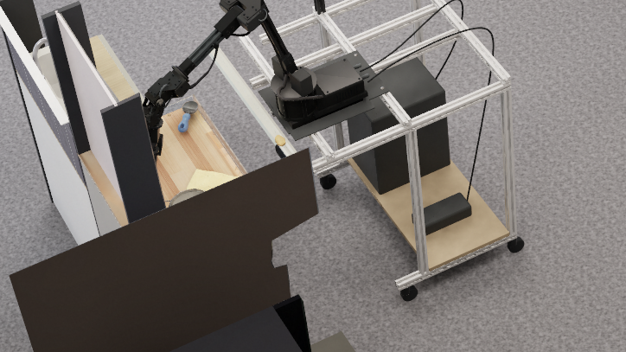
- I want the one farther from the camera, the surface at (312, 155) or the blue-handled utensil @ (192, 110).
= surface at (312, 155)
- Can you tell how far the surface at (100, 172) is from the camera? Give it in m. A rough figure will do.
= 4.4
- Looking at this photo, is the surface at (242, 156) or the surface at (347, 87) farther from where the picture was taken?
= surface at (242, 156)
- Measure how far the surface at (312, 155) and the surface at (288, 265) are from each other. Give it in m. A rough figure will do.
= 0.4
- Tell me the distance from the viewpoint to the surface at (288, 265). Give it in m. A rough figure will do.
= 5.0
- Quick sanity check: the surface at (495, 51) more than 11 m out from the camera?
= no
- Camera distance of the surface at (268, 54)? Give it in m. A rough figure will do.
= 5.5
